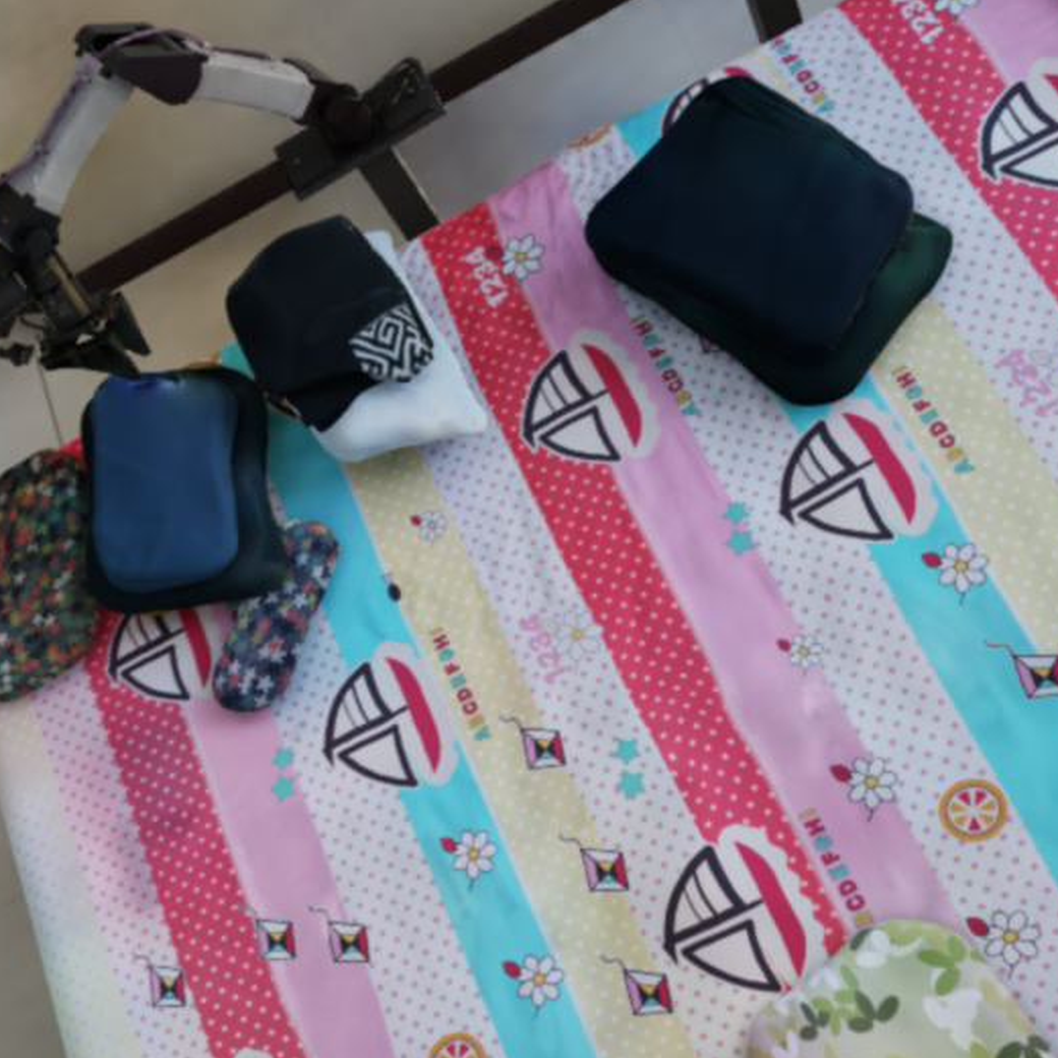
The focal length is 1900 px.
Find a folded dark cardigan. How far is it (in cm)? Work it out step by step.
Location: (692, 188)
Edge pixels: (647, 151), (872, 286)
Size in pixels = √((872 - 647)² + (286 - 151)²) = 262 px
Physical size ≈ 30.5 cm
Distance from the camera = focal length × physical size / size in pixels = 1900 × 30.5 / 262 = 221.2 cm
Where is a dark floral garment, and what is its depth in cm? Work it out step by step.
Location: (253, 666)
Edge pixels: (237, 711), (313, 521)
Size in pixels = √((313 - 237)² + (711 - 521)²) = 205 px
Physical size ≈ 25.1 cm
Distance from the camera = focal length × physical size / size in pixels = 1900 × 25.1 / 205 = 232.6 cm
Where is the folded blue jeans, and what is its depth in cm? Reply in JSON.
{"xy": [135, 523], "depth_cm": 233.3}
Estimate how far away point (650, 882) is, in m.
2.008
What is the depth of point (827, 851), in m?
1.956
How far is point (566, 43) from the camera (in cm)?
309.9
